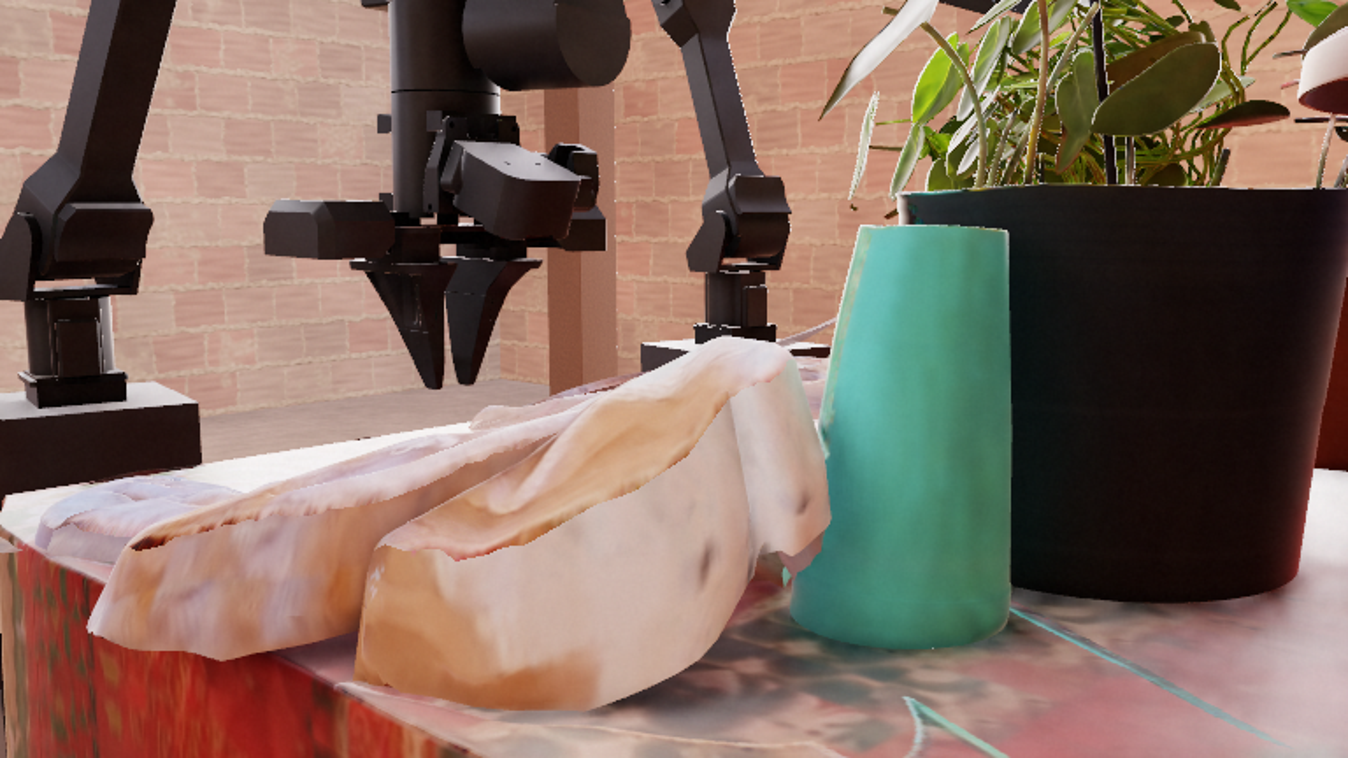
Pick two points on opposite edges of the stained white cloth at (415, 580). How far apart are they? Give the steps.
Physical size ≈ 21.8 cm
Edge pixels: (128, 648), (826, 483)
Apparent size = √((826 − 128)² + (648 − 483)²) = 717 px
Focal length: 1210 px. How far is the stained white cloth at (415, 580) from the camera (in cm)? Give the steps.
Distance = focal length × physical size ÷ apparent size = 1210 × 21.8 ÷ 717 = 36.8 cm
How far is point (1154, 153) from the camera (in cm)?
86.8
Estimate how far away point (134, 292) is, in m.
0.904
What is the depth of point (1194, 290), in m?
0.385
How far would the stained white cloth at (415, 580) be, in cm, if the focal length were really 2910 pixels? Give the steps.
Distance = focal length × physical size ÷ apparent size = 2910 × 21.8 ÷ 717 = 88.5 cm
